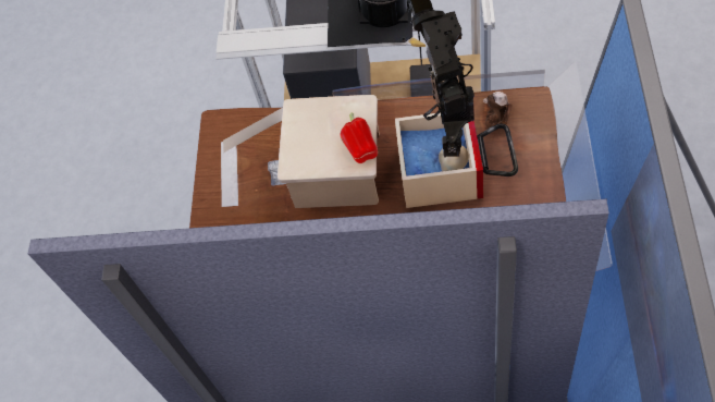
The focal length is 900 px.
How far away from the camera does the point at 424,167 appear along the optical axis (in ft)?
4.623

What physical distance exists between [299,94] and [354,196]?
0.617 metres

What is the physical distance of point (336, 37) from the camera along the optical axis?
159.2cm

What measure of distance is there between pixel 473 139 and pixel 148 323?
545 millimetres

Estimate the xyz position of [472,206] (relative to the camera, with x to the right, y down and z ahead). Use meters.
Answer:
(0.182, 0.009, 1.421)

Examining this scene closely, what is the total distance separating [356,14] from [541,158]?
0.434 metres

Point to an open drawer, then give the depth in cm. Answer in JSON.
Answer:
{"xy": [458, 190], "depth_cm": 139.8}

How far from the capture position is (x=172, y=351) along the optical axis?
1346mm

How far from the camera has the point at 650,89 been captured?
54.88 inches

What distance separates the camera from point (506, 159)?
4.780 feet

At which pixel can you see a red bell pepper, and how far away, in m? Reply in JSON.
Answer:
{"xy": [359, 146], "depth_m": 1.336}

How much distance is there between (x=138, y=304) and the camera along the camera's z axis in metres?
1.203

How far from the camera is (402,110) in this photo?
1.531 metres

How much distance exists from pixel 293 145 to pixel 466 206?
0.945 ft

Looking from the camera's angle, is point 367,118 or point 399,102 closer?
point 367,118

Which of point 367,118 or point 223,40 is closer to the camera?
point 367,118

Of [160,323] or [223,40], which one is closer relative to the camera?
[160,323]

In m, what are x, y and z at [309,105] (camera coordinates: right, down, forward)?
(-0.076, -0.152, 1.433)

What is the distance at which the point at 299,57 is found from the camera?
193.8 cm
